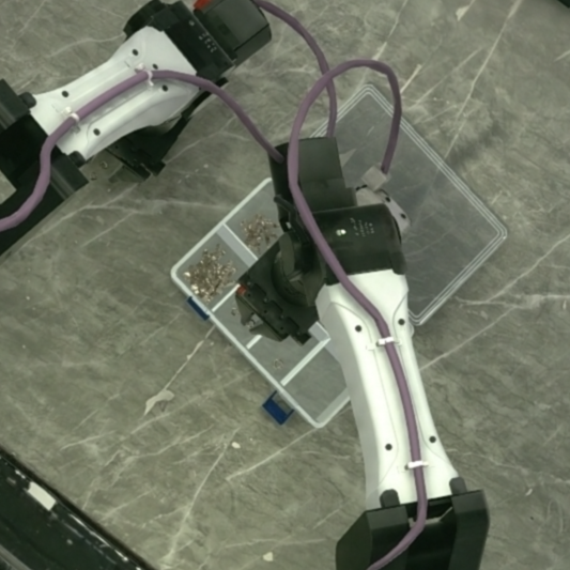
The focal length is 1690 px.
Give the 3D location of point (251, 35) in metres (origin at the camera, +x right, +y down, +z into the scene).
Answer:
(-0.027, -0.203, 1.376)

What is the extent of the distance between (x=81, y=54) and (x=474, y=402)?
500mm

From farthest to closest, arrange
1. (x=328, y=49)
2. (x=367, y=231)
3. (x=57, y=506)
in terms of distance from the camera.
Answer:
(x=328, y=49)
(x=57, y=506)
(x=367, y=231)

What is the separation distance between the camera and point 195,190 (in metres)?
1.59

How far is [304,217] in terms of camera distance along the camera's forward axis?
1.24 metres

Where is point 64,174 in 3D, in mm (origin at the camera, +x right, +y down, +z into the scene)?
(-146, -73, 1122)

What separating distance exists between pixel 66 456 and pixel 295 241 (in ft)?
1.22

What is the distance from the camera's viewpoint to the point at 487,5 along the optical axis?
5.527 ft

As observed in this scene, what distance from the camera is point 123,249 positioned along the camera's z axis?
5.135ft

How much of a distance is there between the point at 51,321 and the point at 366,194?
31.5 cm

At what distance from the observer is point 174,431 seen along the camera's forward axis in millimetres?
1554

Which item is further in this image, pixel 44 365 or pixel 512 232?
pixel 512 232

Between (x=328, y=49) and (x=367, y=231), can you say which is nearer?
(x=367, y=231)

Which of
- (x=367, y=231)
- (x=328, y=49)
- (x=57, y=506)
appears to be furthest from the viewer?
(x=328, y=49)

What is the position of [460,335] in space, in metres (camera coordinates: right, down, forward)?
(0.170, 0.049, 1.632)

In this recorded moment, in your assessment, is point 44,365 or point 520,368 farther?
point 520,368

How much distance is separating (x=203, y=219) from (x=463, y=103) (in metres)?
0.29

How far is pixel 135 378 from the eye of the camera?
155.2 centimetres

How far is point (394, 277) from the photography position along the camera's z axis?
1.27m

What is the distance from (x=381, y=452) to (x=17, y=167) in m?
0.33

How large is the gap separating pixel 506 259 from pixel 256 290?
317mm

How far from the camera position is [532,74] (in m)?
1.69

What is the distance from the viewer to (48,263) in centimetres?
154.7
